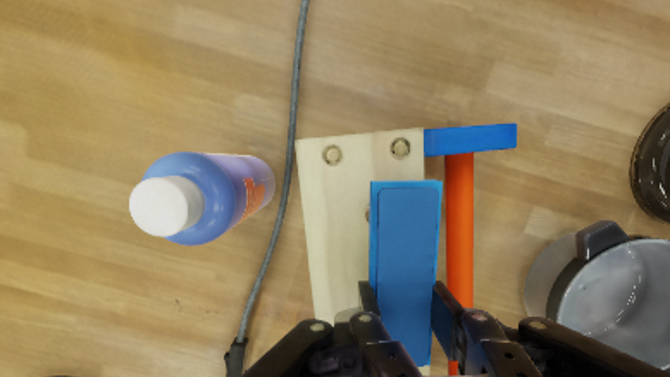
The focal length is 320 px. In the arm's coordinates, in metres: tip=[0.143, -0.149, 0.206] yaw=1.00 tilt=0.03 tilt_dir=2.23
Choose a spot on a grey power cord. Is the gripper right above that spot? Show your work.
Grey power cord: pixel (238, 364)
Where the gripper would land: (368, 235)
Offset right in the image ≈ -0.129 m
Offset up in the image ≈ -0.125 m
Image right, in the arm's axes = (cos(yaw), sin(yaw)) = (cos(1.00), sin(1.00)) = (0.540, 0.841)
Image up, in the arm's axes = (-sin(yaw), cos(yaw)) = (-0.841, 0.540)
Move = offset right · image right + offset up · image up = -0.129 · (0.540, 0.841) + (-0.125) · (-0.841, 0.540) = (0.035, -0.176) m
Goal = tip + move = (0.143, -0.149) + (0.035, -0.176) = (0.178, -0.325) m
Distance to move = √(0.035² + (-0.176)²) = 0.179 m
Lined up (within 0.02 m)? 0.179 ≥ 0.02, so no
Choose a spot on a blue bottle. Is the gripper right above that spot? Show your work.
Blue bottle: pixel (217, 173)
Where the gripper would land: (368, 235)
Offset right in the image ≈ -0.092 m
Offset up in the image ≈ 0.066 m
Image right, in the arm's axes = (cos(yaw), sin(yaw)) = (cos(1.00), sin(1.00)) = (0.540, 0.841)
Image up, in the arm's axes = (-sin(yaw), cos(yaw)) = (-0.841, 0.540)
Move = offset right · image right + offset up · image up = -0.092 · (0.540, 0.841) + 0.066 · (-0.841, 0.540) = (-0.105, -0.042) m
Goal = tip + move = (0.143, -0.149) + (-0.105, -0.042) = (0.038, -0.191) m
Distance to move = √((-0.105)² + (-0.042)²) = 0.113 m
Lined up (within 0.02 m)? 0.113 ≥ 0.02, so no
